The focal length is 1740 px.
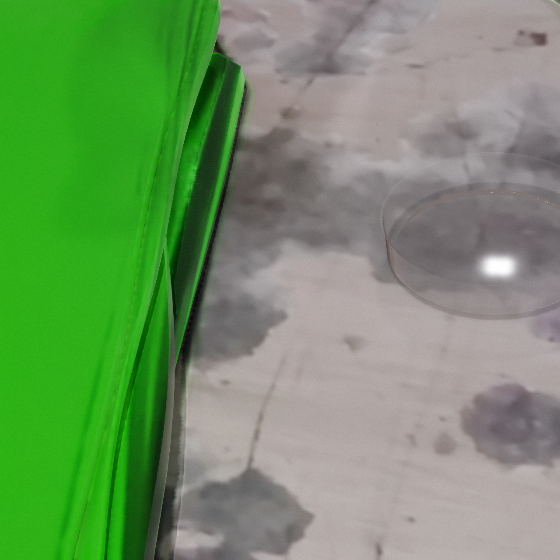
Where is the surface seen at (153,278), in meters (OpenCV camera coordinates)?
(-0.037, -0.001, 0.511)

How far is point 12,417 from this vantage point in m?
0.456

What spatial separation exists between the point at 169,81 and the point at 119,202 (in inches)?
2.80

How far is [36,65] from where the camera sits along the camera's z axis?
0.601m

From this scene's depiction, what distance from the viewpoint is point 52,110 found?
1.891ft

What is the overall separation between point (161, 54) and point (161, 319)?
13.0cm

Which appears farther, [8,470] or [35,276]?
[35,276]

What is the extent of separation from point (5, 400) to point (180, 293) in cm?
8.9

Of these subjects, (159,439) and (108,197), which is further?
(108,197)

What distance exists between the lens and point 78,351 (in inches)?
18.72

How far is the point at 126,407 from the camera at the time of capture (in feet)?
1.560

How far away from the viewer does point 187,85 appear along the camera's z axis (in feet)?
1.939

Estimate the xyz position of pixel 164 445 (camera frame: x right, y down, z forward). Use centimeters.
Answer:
(-3.1, 4.4, 46.5)

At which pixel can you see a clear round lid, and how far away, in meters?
[451, 258], 0.554 meters

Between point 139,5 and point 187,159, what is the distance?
0.070m

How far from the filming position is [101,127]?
0.566 meters

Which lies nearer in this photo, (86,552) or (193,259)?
(86,552)

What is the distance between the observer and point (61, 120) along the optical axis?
1.872ft
